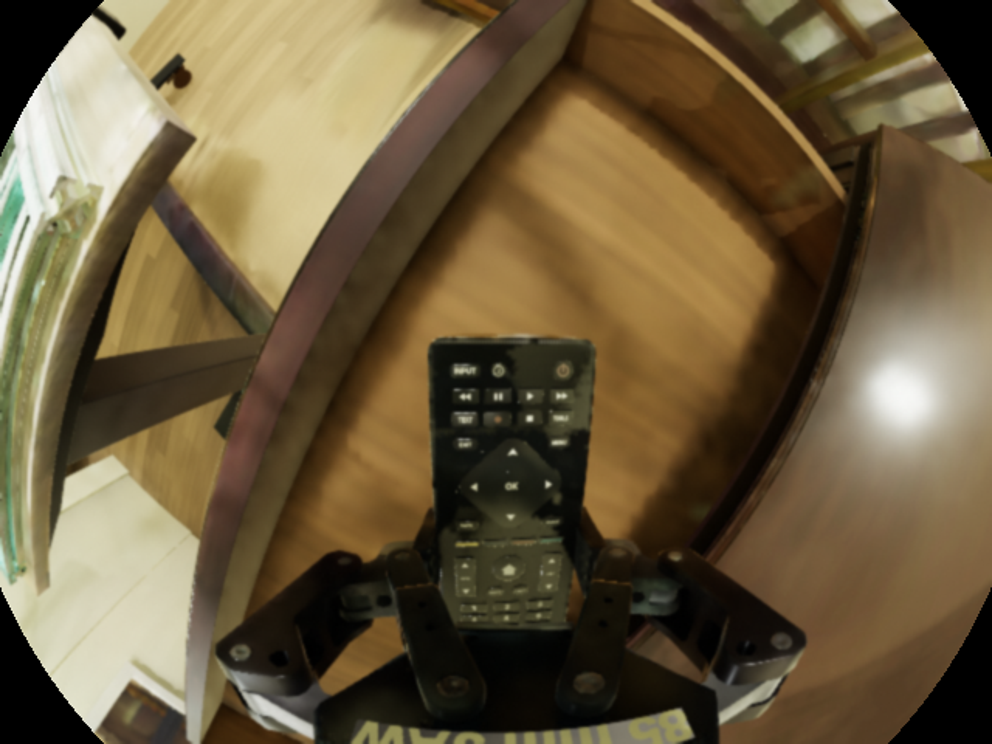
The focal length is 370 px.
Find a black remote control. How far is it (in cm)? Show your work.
Pixel: (496, 506)
Edge pixels: (432, 478), (585, 478)
Span in pixels = 585 - 432 = 153 px
True span ≈ 5.4 cm
Depth = focal length * true span / span in pixels = 370 * 5.4 / 153 = 13.1 cm
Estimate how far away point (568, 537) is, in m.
0.13
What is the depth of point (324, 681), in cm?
27.6
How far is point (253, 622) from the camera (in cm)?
6.3
